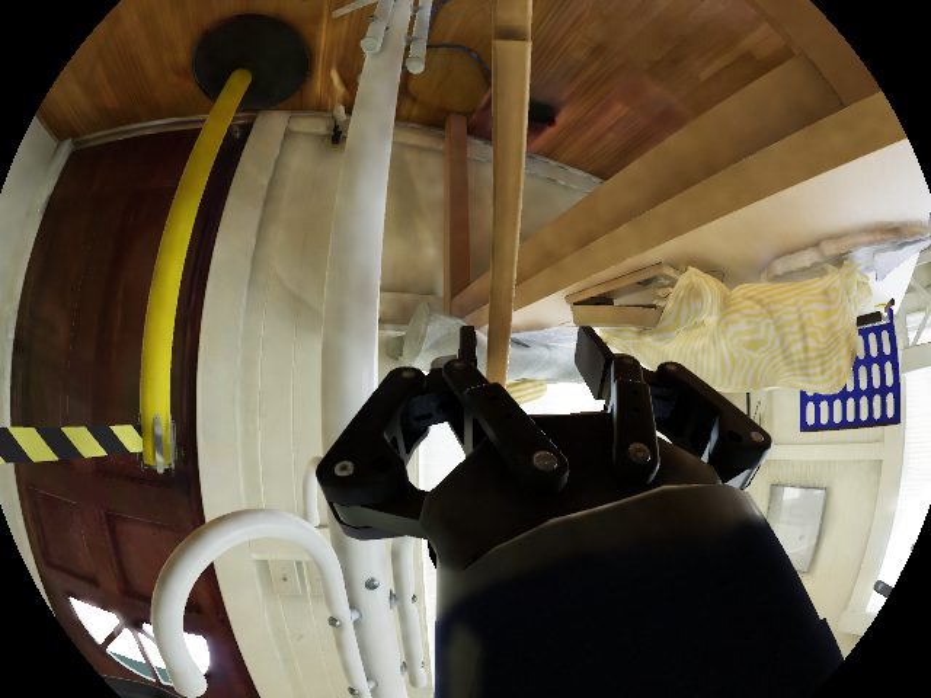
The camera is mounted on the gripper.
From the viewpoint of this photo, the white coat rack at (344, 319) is 7.7in away.
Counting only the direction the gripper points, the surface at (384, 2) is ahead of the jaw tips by 8.5in.
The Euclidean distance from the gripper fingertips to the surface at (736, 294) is 10.0in.
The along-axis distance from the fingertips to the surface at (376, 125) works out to 4.6in.
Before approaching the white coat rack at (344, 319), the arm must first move 4.1in left and 0.1in up.
